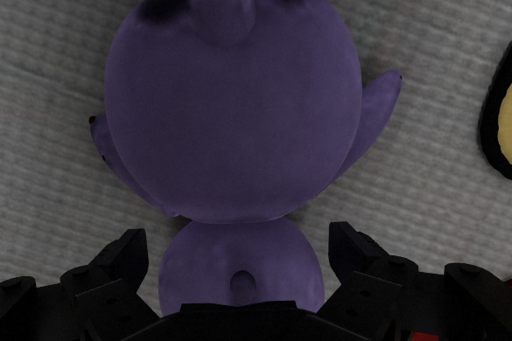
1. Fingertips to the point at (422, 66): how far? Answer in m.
0.158
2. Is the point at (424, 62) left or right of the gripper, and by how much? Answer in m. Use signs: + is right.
0.116
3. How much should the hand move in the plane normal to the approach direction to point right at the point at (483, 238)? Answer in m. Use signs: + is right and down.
(0.169, 0.024)
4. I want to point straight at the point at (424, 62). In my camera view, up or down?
up
